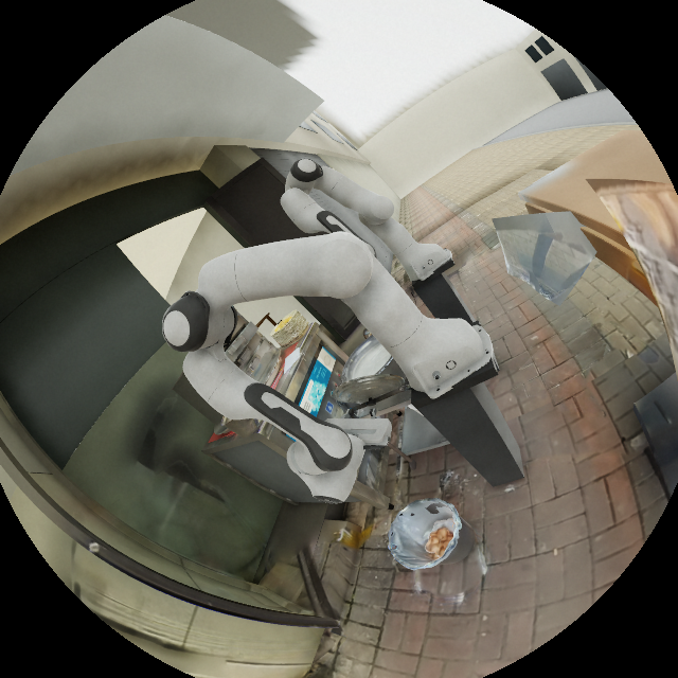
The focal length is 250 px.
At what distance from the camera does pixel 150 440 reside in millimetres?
1047

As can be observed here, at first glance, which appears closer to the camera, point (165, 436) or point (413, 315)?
point (413, 315)

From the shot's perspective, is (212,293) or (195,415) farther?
(195,415)

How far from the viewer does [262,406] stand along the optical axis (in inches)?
18.21

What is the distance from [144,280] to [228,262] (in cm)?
153.2

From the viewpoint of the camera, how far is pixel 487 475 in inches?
28.40

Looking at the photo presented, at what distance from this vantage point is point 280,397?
492 mm

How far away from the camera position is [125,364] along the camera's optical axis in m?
1.105

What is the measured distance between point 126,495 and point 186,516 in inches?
13.98

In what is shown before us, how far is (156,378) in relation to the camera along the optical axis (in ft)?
4.032

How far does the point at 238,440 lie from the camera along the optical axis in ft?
2.772

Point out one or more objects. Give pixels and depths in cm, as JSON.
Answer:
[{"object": "waste bin", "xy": [400, 534], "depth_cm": 70.8}, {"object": "round metal lid", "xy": [353, 387], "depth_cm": 81.4}]

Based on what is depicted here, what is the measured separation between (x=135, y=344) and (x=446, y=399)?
1.634 meters

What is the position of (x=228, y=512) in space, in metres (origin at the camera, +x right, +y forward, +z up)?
(-0.653, 1.152, -1.021)

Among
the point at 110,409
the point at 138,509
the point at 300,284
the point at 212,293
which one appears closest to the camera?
the point at 300,284

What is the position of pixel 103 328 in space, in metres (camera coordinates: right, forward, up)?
(-1.417, 1.056, 0.060)

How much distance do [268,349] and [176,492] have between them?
978 mm

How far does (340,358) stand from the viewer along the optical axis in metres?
1.276
